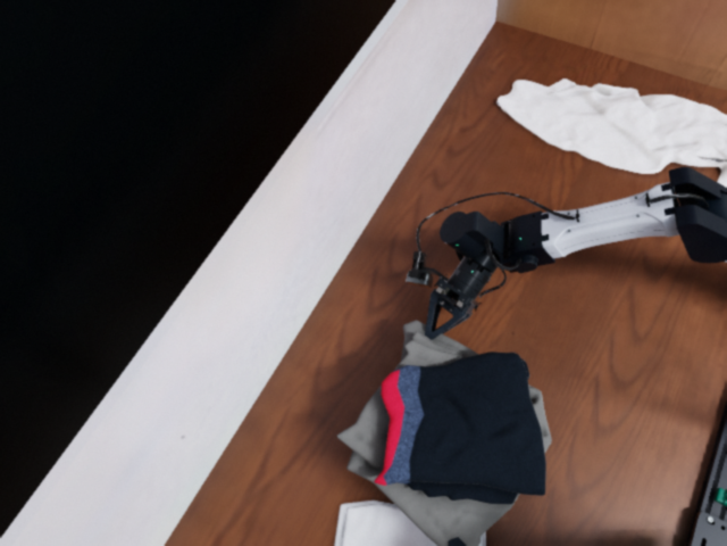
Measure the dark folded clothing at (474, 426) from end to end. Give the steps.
Real span ≈ 22.3 cm
Endpoints: (389, 421), (541, 430)
Span in pixels = √((541 − 389)² + (430 − 421)²) = 152 px
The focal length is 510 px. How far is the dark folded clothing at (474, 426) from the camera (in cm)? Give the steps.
Distance from the camera = focal length × real span ÷ span in pixels = 510 × 22.3 ÷ 152 = 74.8 cm
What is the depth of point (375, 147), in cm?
100.9
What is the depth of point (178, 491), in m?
0.865
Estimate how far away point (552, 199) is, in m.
1.106
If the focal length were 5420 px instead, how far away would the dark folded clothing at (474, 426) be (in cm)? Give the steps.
Distance from the camera = focal length × real span ÷ span in pixels = 5420 × 22.3 ÷ 152 = 795.2 cm
